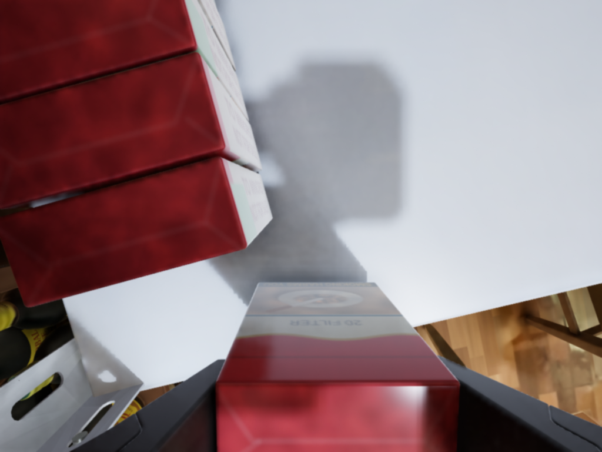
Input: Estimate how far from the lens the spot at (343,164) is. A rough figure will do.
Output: It's about 17 cm away.
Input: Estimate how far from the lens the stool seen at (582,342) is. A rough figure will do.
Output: It's about 89 cm away.
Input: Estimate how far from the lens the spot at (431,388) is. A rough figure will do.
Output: It's about 8 cm away.
